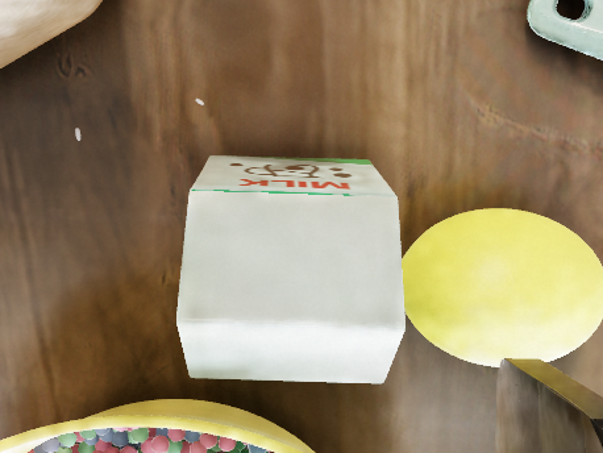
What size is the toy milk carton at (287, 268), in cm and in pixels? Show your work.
Physical size ~ 5.1 cm
Edges: (181, 265), (402, 272)
Apparent size = sqrt((402 - 181)**2 + (272 - 265)**2) = 221 px
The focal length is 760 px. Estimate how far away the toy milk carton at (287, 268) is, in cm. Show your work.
Distance from the camera = focal length * physical size / apparent size = 760 * 5.1 / 221 = 17.5 cm
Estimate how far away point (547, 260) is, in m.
0.20
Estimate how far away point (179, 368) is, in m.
0.26
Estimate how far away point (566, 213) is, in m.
0.24
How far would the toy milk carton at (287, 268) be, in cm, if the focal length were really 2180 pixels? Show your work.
Distance from the camera = focal length * physical size / apparent size = 2180 * 5.1 / 221 = 50.3 cm
